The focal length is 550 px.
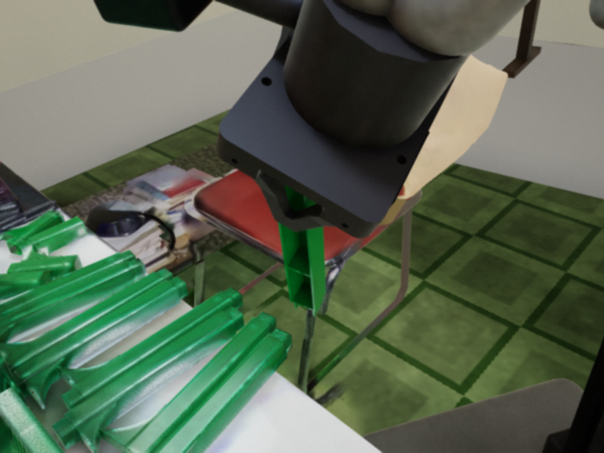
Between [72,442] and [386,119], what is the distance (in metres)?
0.35

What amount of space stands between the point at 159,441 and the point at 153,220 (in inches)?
40.96

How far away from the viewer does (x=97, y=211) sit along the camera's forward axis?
1.30 m

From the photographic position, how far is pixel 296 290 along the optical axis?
14.67 inches

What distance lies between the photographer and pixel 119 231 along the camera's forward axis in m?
1.27

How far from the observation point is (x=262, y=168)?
18.9 cm

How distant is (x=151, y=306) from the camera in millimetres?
506

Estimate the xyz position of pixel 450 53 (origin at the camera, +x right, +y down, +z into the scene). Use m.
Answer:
(0.044, -0.051, 0.163)

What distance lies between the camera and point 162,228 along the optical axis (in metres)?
1.36

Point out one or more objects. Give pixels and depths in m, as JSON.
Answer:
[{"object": "green plastic block", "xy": [302, 292], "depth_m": 0.376}]

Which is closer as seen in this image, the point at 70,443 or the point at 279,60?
the point at 279,60

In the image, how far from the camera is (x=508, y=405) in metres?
1.02

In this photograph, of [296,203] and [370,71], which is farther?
[296,203]

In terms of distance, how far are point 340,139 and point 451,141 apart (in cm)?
63.5

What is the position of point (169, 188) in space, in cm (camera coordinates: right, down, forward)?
(-32.7, -9.4, 135.2)

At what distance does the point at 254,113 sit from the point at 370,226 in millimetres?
57

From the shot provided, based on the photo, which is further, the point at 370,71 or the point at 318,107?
the point at 318,107

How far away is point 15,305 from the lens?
511 millimetres
